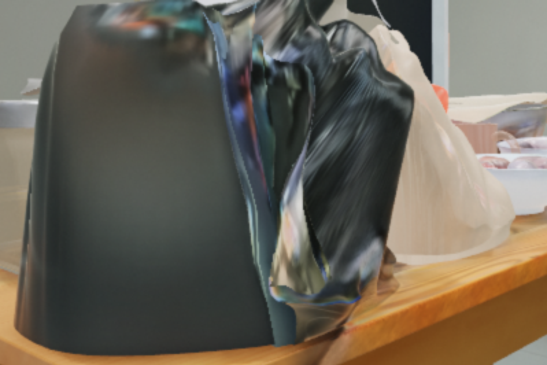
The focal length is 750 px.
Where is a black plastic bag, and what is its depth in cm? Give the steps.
Pixel: (232, 147)
Endpoints: (29, 178), (398, 178)
Apparent span = 398 - 29 = 369 px
Real span ≈ 24.1 cm
Distance = focal length × real span / apparent span = 750 × 24.1 / 369 = 49.0 cm
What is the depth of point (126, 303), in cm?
44.0
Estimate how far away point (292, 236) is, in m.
0.455
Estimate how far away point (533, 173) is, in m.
0.786
